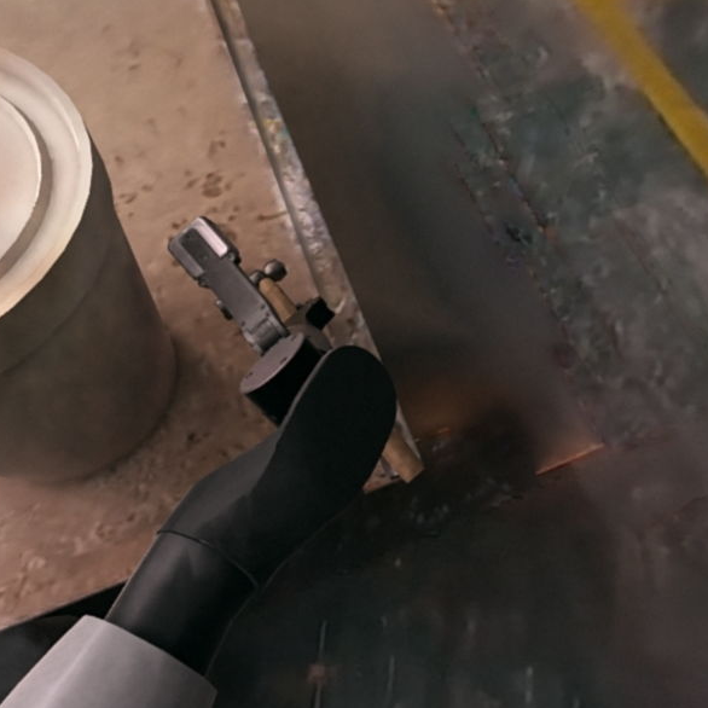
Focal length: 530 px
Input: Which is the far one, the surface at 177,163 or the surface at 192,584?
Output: Looks like the surface at 177,163.
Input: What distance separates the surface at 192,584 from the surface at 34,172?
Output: 11.1 in
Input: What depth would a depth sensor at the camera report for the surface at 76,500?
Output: That's 23.6 in.
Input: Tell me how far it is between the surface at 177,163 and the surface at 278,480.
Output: Best guess: 25.3 in.
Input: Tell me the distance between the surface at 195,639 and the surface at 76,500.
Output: Around 15.8 in, point to point.
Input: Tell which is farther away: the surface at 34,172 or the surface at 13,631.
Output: The surface at 13,631 is further away.
